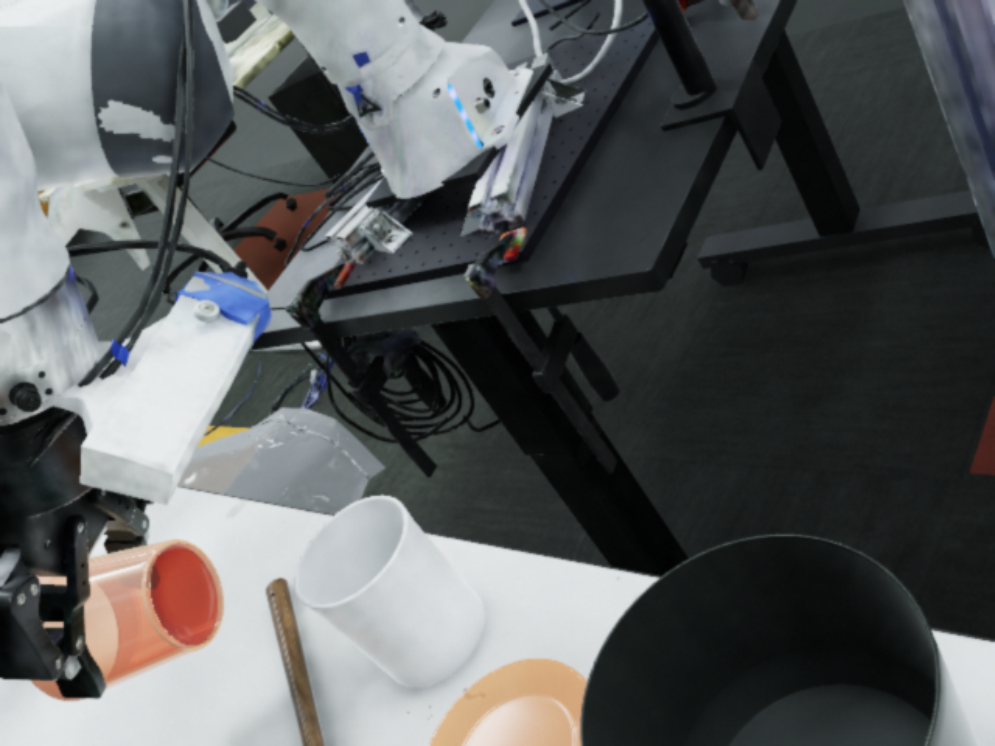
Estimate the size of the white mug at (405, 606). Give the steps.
Physical span ≈ 10.6 cm
Edges: (323, 524), (462, 663)
Span in pixels = sqrt((462 - 323)^2 + (663 - 524)^2) = 197 px
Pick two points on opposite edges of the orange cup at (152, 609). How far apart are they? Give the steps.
Physical span ≈ 6.2 cm
Edges: (126, 550), (174, 660)
Span in pixels = sqrt((174 - 126)^2 + (660 - 550)^2) = 120 px
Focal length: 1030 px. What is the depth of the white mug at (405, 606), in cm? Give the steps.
Depth = focal length * physical span / span in pixels = 1030 * 10.6 / 197 = 55.4 cm
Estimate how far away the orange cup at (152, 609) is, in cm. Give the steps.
Depth = focal length * physical span / span in pixels = 1030 * 6.2 / 120 = 53.2 cm
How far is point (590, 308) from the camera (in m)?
2.404
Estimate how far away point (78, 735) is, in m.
0.698
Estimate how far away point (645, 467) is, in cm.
191.9
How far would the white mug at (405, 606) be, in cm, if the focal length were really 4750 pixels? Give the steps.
Depth = focal length * physical span / span in pixels = 4750 * 10.6 / 197 = 255.6 cm
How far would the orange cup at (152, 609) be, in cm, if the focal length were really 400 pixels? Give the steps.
Depth = focal length * physical span / span in pixels = 400 * 6.2 / 120 = 20.7 cm
